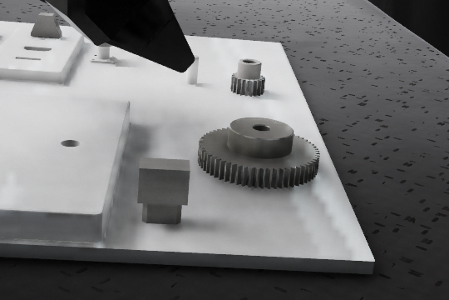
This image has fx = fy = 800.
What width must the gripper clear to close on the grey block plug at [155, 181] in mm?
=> 21 millimeters.
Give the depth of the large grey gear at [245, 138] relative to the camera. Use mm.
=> 394 millimeters.
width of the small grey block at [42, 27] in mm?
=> 18 millimeters.
